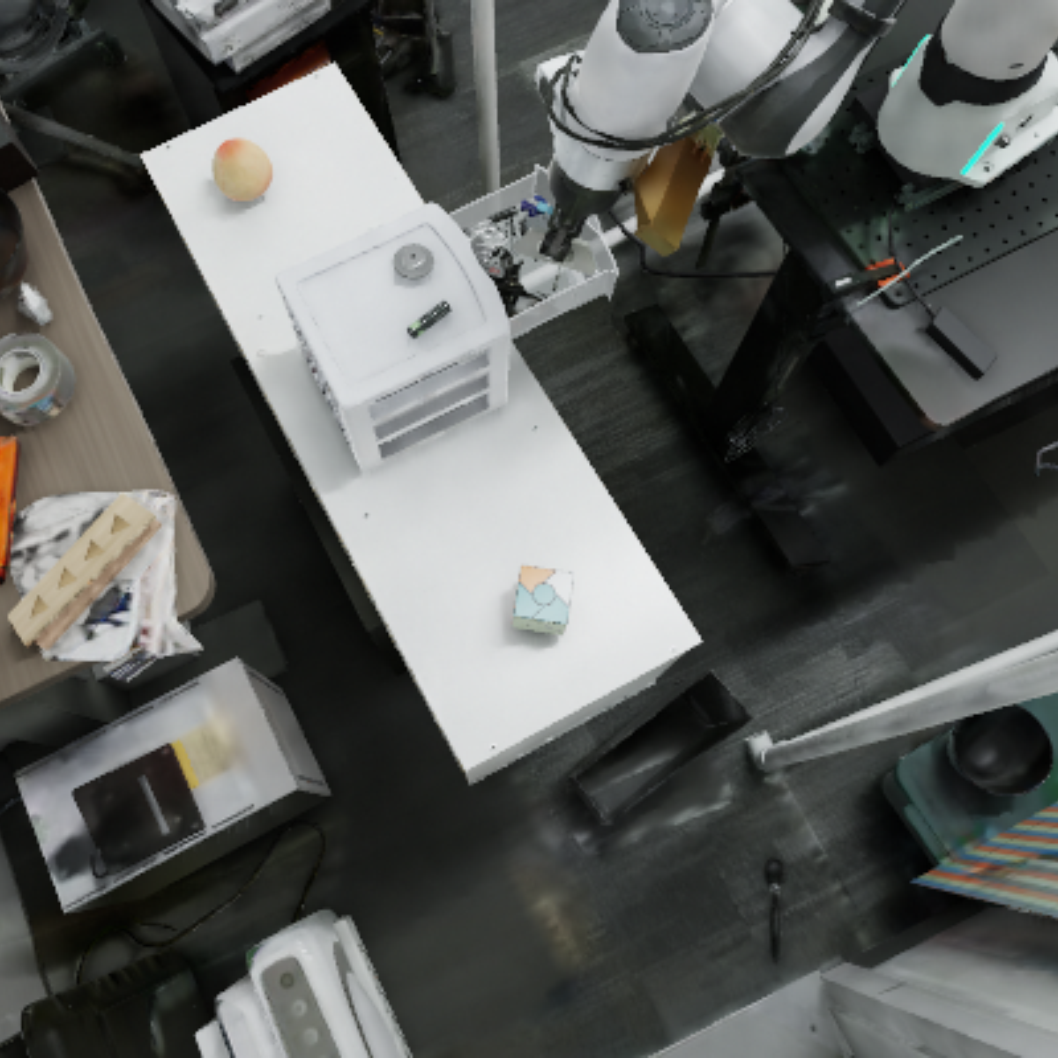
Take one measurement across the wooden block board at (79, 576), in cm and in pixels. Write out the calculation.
True size ≈ 20.8 cm
Opposite edges: (21, 639), (143, 508)
Size in the image = √((143 − 21)² + (639 − 508)²) = 179 px
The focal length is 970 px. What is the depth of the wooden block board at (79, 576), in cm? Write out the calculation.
Distance = focal length × true size / size in the image = 970 × 20.8 / 179 = 112.7 cm
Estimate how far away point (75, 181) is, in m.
2.266
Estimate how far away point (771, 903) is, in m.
1.699
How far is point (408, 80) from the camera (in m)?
2.284
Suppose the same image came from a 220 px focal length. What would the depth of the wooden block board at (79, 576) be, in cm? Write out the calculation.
Distance = focal length × true size / size in the image = 220 × 20.8 / 179 = 25.6 cm
